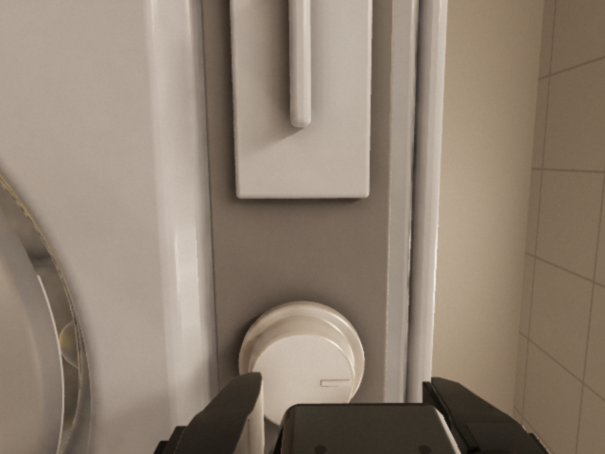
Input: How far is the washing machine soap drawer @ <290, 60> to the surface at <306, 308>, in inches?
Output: I'd say 3.5 inches.
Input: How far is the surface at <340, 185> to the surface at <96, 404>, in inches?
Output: I'd say 4.8 inches.
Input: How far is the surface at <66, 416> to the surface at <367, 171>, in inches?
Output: I'd say 11.0 inches.
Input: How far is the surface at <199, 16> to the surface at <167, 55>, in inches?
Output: I'd say 0.9 inches.
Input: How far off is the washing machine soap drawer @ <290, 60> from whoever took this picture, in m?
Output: 0.141 metres or so.
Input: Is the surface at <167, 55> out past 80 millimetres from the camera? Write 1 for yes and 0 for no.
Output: 1
